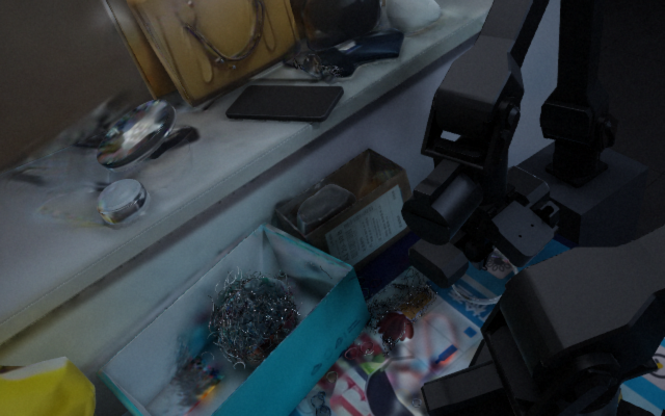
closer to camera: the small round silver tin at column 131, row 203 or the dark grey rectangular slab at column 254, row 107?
the small round silver tin
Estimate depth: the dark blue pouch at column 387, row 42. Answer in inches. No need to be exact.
31 inches
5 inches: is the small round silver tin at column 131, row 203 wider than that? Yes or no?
no
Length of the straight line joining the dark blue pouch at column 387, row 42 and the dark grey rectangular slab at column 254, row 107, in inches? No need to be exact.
9 inches
